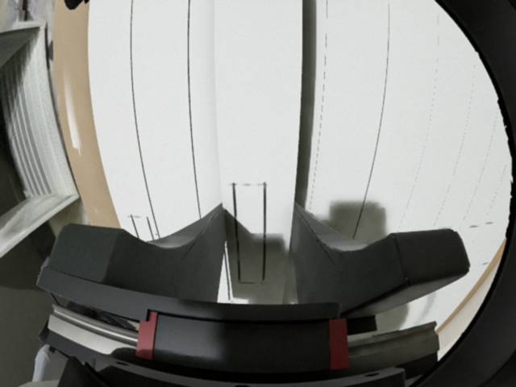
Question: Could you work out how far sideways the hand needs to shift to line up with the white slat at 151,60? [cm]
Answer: Roughly 7.1 cm to the left.

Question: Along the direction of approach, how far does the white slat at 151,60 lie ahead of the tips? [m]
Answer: Close to 0.056 m.

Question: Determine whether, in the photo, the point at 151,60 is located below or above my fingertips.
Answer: In the photo, the point at 151,60 is above the fingertips.

